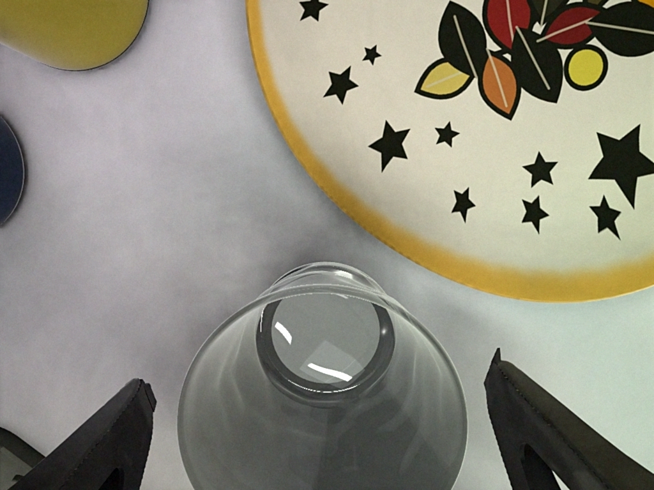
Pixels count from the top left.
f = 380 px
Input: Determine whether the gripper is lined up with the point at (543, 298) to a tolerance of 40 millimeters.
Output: no
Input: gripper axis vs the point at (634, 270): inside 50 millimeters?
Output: no
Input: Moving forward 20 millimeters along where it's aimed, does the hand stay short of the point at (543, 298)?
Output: yes
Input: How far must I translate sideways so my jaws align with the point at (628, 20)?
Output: That's 124 millimeters right.
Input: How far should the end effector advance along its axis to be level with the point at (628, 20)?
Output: Still 105 millimeters.
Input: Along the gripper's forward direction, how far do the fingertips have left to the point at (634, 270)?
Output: It's 44 millimeters.
